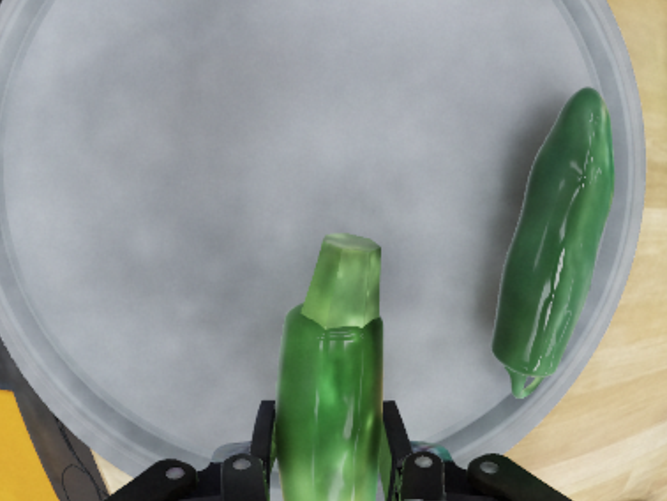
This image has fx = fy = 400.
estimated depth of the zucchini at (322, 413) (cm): 11.2
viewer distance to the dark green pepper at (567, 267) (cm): 13.4
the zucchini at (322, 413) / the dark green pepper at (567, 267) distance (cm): 10.4
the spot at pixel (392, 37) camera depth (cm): 14.3
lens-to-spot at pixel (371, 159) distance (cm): 15.2
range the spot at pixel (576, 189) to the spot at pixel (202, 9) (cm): 16.0
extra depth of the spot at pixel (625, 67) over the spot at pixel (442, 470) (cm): 5.1
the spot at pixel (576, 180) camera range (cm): 12.9
